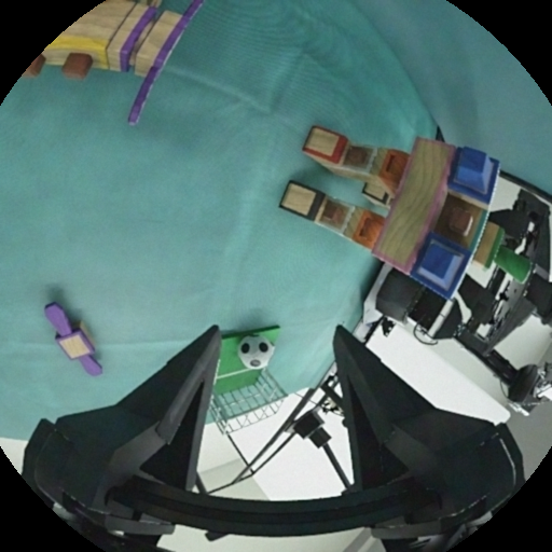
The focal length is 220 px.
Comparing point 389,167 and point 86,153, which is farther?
point 389,167

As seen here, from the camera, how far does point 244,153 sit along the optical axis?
0.17m

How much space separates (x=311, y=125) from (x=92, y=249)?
0.756 feet

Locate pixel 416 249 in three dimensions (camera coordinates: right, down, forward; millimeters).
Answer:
(87, -16, 119)

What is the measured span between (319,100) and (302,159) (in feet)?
0.23

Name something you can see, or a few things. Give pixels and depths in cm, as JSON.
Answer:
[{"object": "purple-trimmed wooden block", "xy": [76, 340], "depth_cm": 13.6}, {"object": "green-trimmed wooden block", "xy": [483, 259], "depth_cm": 10.6}, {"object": "blue-topped wooden block", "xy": [472, 184], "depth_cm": 8.7}, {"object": "toy soccer goal", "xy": [234, 377], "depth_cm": 31.8}]

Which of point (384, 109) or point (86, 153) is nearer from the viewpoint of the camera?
point (86, 153)

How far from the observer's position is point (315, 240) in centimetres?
27.9

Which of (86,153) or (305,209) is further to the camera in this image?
(305,209)

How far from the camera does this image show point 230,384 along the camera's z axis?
322mm

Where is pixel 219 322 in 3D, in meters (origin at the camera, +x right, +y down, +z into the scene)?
(-0.066, 0.055, 0.251)

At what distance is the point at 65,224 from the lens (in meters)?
0.11

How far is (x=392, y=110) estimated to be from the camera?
240mm

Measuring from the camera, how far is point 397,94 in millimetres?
228

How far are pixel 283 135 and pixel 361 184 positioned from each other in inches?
5.90

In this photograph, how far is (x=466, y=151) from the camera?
7.9 cm

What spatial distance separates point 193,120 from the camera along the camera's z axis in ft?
0.43

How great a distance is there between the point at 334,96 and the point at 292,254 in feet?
0.64
